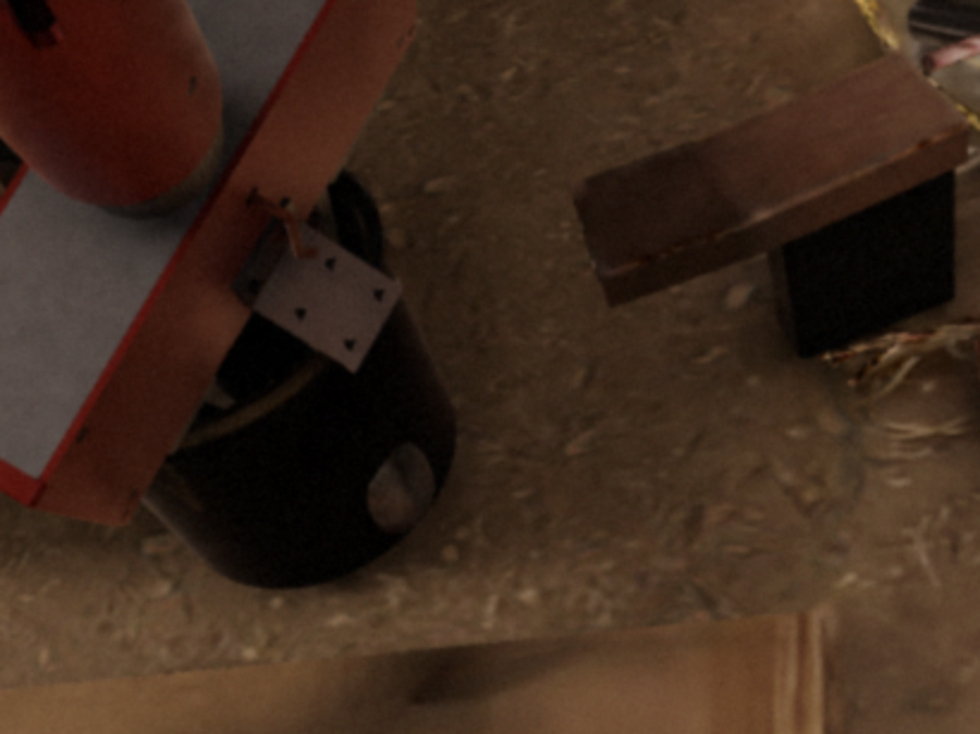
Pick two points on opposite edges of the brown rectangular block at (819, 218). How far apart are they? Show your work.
True span ≈ 12.1 cm
Endpoints: (607, 304), (968, 158)
Span in the image = √((968 − 607)² + (304 − 158)²) = 389 px
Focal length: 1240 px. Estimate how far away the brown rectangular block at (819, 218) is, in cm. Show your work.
Distance from the camera = focal length × true span ÷ span in the image = 1240 × 12.1 ÷ 389 = 38.6 cm
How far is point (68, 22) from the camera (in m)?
0.180
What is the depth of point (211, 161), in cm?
26.6
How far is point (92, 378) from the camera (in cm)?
26.6
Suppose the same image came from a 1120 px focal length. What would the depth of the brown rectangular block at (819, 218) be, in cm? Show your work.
Distance from the camera = focal length × true span ÷ span in the image = 1120 × 12.1 ÷ 389 = 34.8 cm
